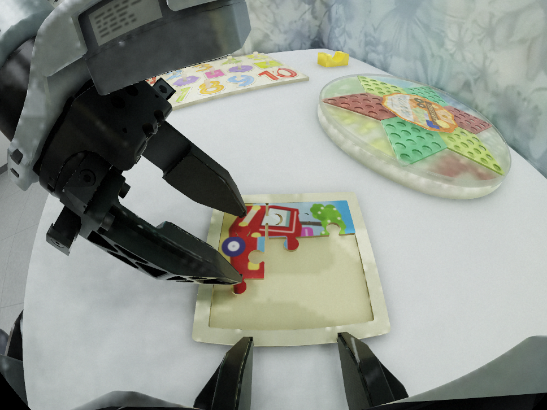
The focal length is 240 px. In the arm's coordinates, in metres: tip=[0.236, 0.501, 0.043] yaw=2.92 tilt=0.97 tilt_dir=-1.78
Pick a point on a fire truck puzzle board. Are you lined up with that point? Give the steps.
Fire truck puzzle board: at (292, 286)
Spot straight below the gripper: (295, 343)
Gap right in the image: about -0.001 m
Gap up in the image: about 0.035 m
Image right, in the arm's axes = (cos(yaw), sin(yaw)) = (cos(2.92), sin(2.92)) = (-0.976, 0.220)
Image up, in the arm's axes = (-sin(yaw), cos(yaw)) = (-0.220, -0.976)
Move = gap right * image right + gap up * image up = -0.001 * (-0.976, 0.220) + 0.035 * (-0.220, -0.976) = (-0.007, -0.034) m
Target = tip + move = (0.236, 0.501) + (-0.007, -0.034) = (0.229, 0.467) m
Distance to move = sqrt((-0.007)^2 + (-0.034)^2) = 0.035 m
Lined up (within 0.02 m)? 0.035 >= 0.02, so no
